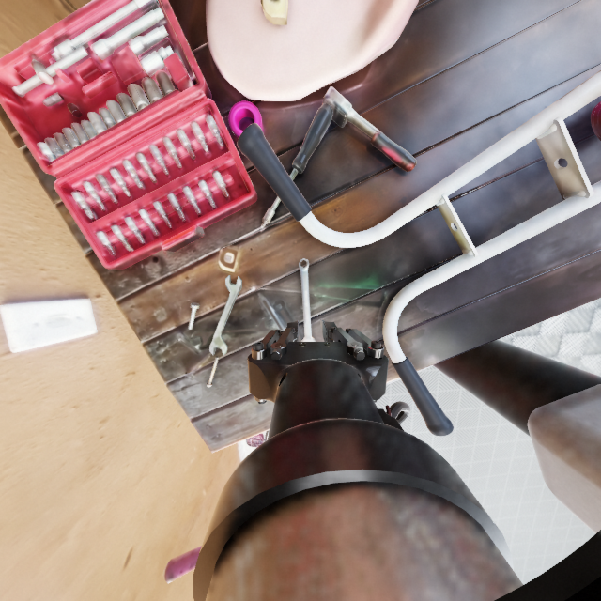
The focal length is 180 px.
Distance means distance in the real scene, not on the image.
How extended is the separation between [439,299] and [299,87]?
35.1 cm

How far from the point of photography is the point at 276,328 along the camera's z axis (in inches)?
11.66

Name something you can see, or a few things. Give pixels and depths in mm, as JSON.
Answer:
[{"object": "red socket set case", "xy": [195, 101], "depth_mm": 225}, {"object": "silver combination wrench", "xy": [307, 318], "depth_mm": 290}, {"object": "white wall plate", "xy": [51, 326], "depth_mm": 348}, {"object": "magenta ring", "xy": [248, 109], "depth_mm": 234}]

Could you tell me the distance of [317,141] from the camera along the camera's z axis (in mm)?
239

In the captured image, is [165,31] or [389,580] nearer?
[389,580]

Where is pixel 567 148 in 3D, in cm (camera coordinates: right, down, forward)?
(27.2, -15.5, 18.6)

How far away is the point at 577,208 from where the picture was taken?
0.198 m

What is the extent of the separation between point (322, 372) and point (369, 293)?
0.780ft

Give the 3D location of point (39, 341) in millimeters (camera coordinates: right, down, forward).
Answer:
(-474, 74, 332)

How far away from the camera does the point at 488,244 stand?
22.9 centimetres

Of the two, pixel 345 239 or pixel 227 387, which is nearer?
pixel 345 239

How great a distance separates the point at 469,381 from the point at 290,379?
0.465 metres

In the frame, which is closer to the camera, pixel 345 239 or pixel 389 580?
pixel 389 580

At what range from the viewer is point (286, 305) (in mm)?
291

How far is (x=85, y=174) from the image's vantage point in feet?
0.786

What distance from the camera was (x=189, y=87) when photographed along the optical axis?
222 millimetres

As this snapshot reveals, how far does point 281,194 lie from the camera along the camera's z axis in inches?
8.82

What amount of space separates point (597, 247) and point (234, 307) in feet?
1.846
